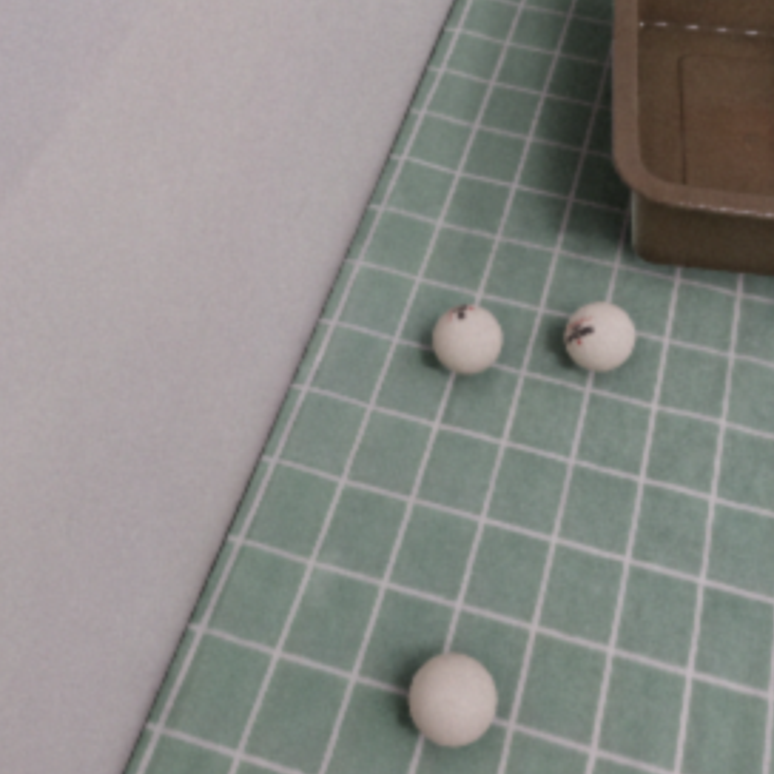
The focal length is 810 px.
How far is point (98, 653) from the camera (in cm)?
32.2
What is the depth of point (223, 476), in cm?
41.0
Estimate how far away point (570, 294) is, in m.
0.510
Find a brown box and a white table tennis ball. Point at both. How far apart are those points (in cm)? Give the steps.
Brown box: at (698, 157), depth ~ 56.6 cm
White table tennis ball: at (456, 715), depth ~ 35.1 cm
Difference across the image ~ 34.9 cm
Depth difference = 56.6 - 35.1 = 21.5 cm
Total distance = sqrt(difference across the image**2 + depth difference**2) = sqrt(34.9**2 + 21.5**2) = 41.0 cm
